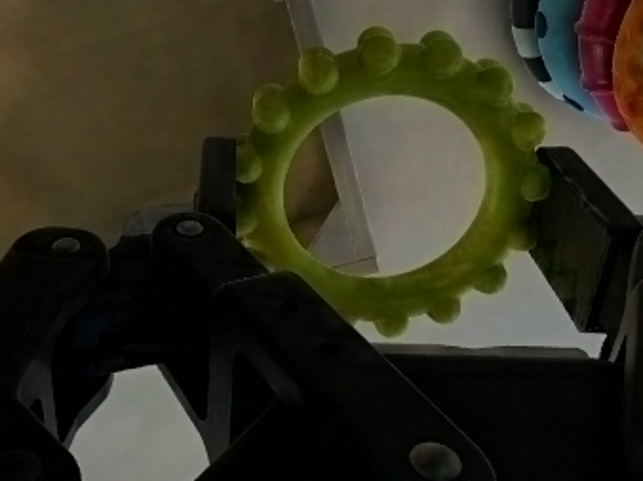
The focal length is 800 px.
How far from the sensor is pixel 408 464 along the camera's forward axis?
3.04 inches

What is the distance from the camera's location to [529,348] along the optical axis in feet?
0.353

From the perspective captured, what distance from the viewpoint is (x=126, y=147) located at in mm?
363

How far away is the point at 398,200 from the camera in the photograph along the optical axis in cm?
39.6

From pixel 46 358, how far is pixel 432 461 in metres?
0.050

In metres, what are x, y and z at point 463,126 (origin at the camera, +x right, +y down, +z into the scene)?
(0.065, -0.054, 0.381)

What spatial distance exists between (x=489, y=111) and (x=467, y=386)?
0.073 m

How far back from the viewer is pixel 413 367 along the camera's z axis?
10.0 cm

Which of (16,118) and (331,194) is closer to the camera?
(16,118)

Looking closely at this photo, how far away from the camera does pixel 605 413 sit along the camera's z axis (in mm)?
97

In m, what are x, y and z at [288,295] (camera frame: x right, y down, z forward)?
(-0.004, 0.007, 0.100)

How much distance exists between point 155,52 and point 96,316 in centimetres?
25.0

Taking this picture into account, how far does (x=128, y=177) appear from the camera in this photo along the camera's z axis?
370 mm

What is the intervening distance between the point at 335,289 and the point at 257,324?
8.0 cm

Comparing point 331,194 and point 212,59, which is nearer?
point 212,59

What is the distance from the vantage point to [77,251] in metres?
0.112

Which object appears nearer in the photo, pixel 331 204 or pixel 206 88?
pixel 206 88

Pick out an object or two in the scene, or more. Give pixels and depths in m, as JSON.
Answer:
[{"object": "lime green ring", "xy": [506, 147], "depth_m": 0.160}]
